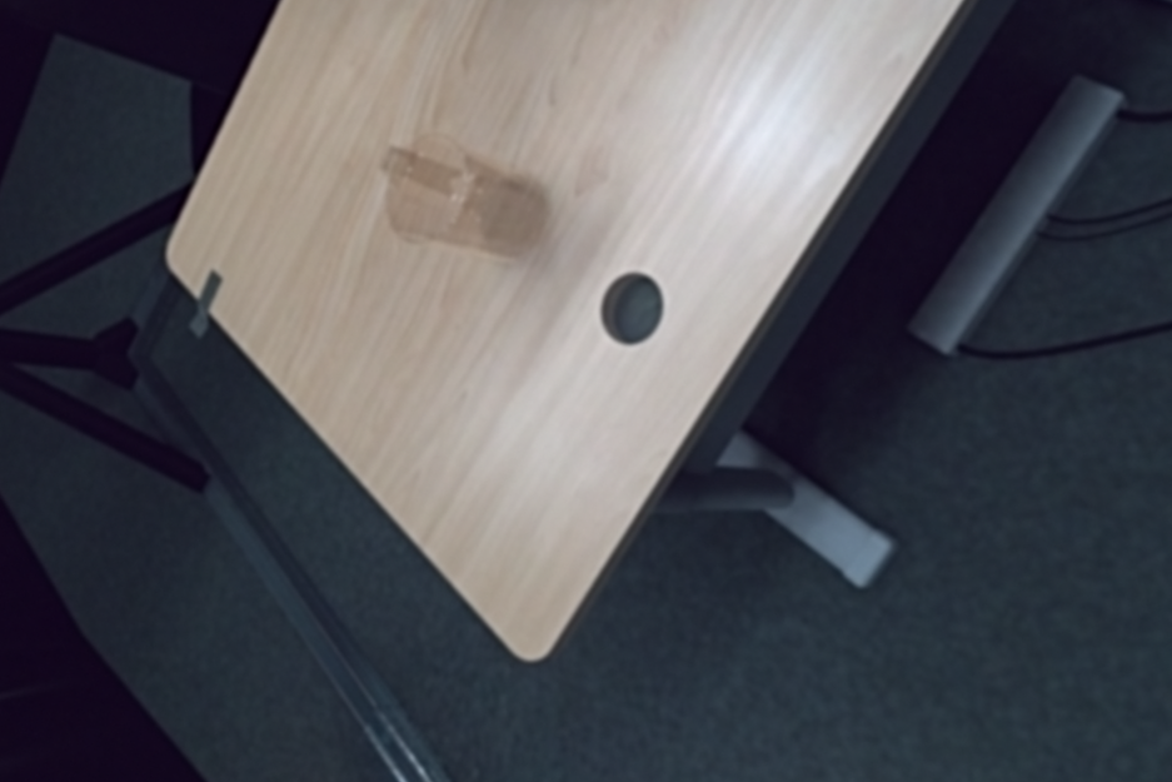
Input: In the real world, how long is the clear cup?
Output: 0.121 m
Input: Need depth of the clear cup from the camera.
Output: 0.808 m
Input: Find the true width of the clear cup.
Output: 0.073 m
